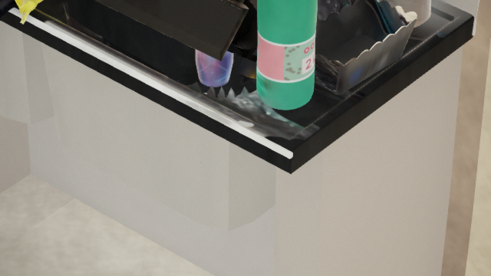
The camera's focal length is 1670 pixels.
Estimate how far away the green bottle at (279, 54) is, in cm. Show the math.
Real size: about 8.5 cm
Edge pixels: (257, 54), (314, 54)
Size in pixels = 314 - 257 = 57 px
Distance from the camera = focal length * real size / size in pixels = 1670 * 8.5 / 57 = 249.0 cm
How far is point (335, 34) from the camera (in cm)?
263.6
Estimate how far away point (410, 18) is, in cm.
260.7
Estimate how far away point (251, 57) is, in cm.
279.8
